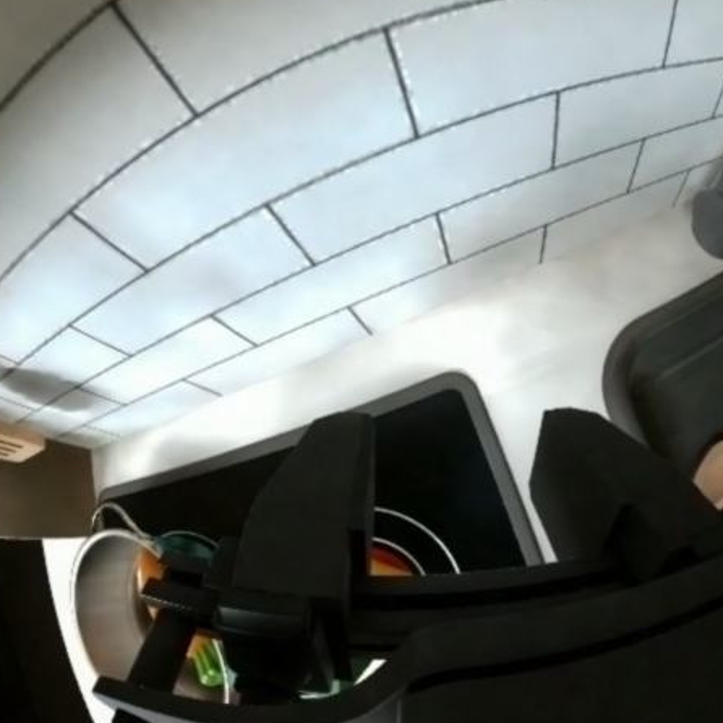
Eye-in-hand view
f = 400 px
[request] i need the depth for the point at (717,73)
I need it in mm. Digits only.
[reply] 80
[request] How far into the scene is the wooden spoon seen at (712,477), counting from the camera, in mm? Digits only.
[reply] 168
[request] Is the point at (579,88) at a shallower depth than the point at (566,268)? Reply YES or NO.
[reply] YES
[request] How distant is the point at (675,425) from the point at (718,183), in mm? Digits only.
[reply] 146
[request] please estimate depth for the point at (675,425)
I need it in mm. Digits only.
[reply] 189
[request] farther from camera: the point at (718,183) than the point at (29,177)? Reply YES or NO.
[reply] YES
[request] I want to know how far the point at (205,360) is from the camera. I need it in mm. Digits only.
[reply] 186
